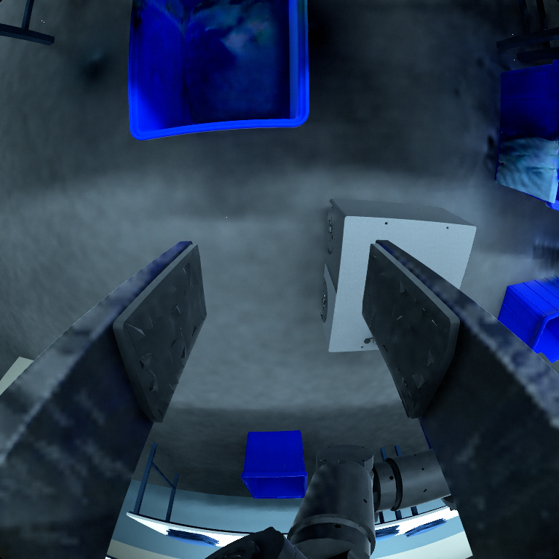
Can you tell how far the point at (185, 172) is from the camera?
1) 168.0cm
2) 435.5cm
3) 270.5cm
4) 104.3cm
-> 4
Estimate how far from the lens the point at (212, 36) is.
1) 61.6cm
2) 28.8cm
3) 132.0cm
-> 1
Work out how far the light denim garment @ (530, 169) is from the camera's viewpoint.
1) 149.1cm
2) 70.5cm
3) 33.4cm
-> 2
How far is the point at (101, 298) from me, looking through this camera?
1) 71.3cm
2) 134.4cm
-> 2
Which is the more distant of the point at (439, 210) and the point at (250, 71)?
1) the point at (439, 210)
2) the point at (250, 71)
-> 1
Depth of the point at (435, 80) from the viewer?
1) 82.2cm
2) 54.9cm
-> 1
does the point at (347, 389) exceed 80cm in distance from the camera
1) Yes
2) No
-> 1
